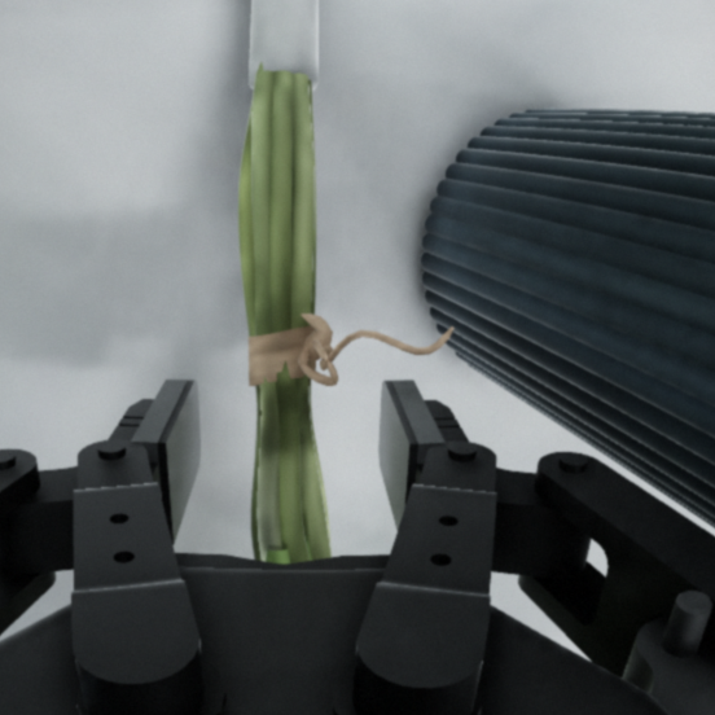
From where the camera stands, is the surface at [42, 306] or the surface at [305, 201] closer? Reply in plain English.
Between the surface at [42, 306] and the surface at [305, 201], the one that comes first in depth is the surface at [305, 201].

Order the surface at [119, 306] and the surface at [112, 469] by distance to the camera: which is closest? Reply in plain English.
Comparing the surface at [119, 306] with the surface at [112, 469], the nearer to the camera is the surface at [112, 469].

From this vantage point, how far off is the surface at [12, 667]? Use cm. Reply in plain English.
The surface at [12, 667] is at a depth of 6.2 cm.

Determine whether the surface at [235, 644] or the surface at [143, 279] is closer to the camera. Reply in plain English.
Weighing the surface at [235, 644] against the surface at [143, 279] for camera distance, the nearer is the surface at [235, 644].

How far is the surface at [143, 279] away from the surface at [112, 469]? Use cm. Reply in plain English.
The real-world distance between the surface at [143, 279] and the surface at [112, 469] is approximately 9.6 cm.

